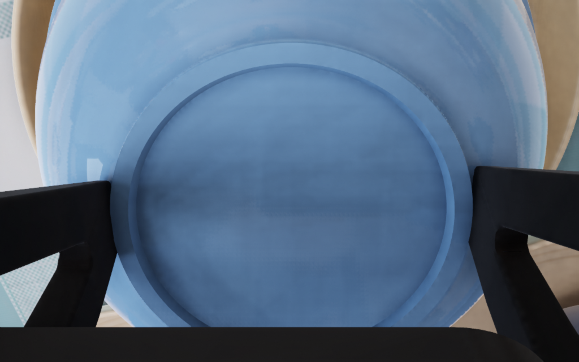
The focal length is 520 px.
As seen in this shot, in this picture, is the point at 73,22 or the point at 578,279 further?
the point at 578,279

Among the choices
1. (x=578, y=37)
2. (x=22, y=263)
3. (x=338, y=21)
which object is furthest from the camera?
(x=578, y=37)

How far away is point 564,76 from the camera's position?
0.184 metres

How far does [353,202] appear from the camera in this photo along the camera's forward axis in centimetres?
10.3

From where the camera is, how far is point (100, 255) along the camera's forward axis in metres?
0.096

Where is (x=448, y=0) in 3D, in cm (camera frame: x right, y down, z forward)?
(3.0, -3.4, 9.8)

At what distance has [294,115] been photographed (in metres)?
0.096

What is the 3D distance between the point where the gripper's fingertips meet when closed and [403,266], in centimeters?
2.7

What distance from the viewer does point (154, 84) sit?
0.311 feet

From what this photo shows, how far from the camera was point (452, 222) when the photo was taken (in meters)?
0.103

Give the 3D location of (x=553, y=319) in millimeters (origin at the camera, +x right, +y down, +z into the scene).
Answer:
(41, 22, 82)

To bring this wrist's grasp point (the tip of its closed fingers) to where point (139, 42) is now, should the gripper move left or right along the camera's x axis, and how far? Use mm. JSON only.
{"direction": "left", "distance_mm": 28}

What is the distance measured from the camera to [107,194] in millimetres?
100

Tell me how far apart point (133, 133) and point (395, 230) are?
5.4 cm

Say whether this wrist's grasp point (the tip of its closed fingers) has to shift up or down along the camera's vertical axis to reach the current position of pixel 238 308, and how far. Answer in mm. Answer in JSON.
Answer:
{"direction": "down", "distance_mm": 23}

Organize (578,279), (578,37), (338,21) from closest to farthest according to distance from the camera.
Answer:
1. (338,21)
2. (578,37)
3. (578,279)

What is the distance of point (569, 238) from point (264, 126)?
53 mm

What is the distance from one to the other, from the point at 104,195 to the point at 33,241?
0.026 meters

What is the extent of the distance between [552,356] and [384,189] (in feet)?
0.131

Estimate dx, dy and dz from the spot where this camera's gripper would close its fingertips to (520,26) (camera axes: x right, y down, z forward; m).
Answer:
(0.051, -0.039, 0.010)

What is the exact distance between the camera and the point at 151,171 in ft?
0.329

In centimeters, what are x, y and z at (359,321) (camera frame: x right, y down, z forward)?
(1.5, 3.1, 11.3)

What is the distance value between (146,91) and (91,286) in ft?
0.119

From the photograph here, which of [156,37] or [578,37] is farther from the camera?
[578,37]

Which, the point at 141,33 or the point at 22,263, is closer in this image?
the point at 22,263

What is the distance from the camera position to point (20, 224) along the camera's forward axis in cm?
6.9
